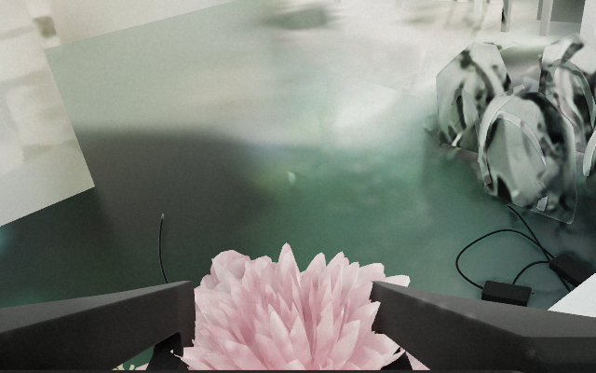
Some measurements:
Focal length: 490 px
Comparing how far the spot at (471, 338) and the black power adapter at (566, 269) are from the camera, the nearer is the spot at (471, 338).
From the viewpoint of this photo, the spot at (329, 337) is 105mm away.
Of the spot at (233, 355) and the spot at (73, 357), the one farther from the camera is the spot at (233, 355).
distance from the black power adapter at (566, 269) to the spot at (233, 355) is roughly 1657mm
